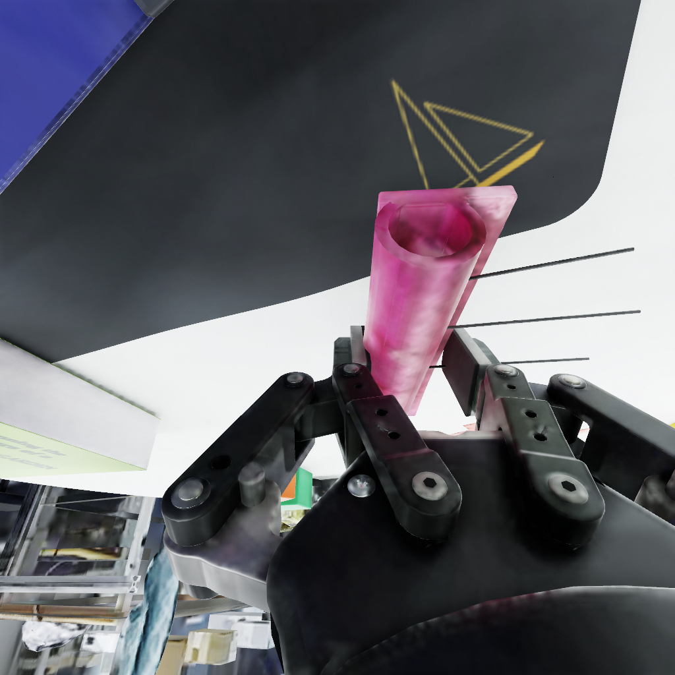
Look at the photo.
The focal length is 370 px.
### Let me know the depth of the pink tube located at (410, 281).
Looks like 9.4 cm.

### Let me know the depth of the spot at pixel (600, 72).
Looks like 10.9 cm.

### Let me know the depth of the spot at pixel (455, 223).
Looks like 10.3 cm.

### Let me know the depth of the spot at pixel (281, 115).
Looks like 11.9 cm.

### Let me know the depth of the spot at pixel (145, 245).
Looks like 16.6 cm.

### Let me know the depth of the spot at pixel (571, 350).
Looks like 25.0 cm.

